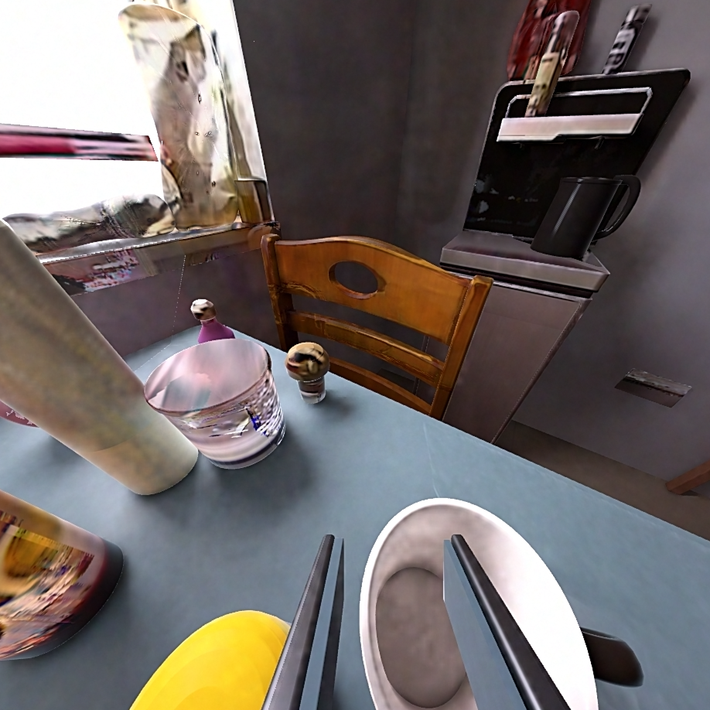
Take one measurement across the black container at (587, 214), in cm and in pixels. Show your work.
Real size ≈ 16.6 cm
Endpoints: (553, 199), (617, 228)
Size in pixels = sqrt((617 - 553)^2 + (228 - 199)^2) = 70 px
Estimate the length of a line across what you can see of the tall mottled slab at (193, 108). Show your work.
Real size ≈ 13.0 cm
Endpoints: (153, 122), (224, 98)
Size in pixels = sqrt((224 - 153)^2 + (122 - 98)^2) = 75 px
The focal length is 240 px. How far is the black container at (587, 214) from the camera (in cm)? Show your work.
Distance from the camera = focal length * real size / size in pixels = 240 * 16.6 / 70 = 56.9 cm
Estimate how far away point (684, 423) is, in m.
0.86
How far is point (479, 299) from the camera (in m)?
0.29
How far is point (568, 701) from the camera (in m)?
0.08
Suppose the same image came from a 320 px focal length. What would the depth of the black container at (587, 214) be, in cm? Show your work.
Distance from the camera = focal length * real size / size in pixels = 320 * 16.6 / 70 = 75.9 cm
